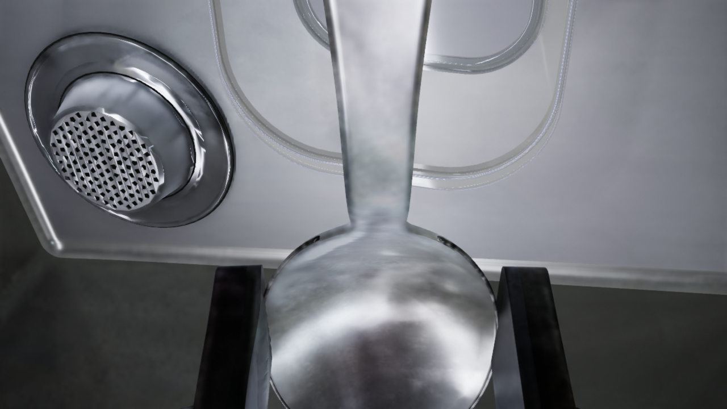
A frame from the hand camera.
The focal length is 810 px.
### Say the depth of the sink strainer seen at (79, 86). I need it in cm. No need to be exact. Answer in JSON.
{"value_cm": 39}

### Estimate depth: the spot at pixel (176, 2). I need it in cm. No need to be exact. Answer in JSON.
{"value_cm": 36}

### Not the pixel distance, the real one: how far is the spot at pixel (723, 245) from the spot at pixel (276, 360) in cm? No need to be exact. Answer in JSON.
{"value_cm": 28}

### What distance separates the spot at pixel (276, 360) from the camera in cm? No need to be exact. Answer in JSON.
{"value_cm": 14}

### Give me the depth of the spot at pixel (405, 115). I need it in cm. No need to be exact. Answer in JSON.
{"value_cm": 8}

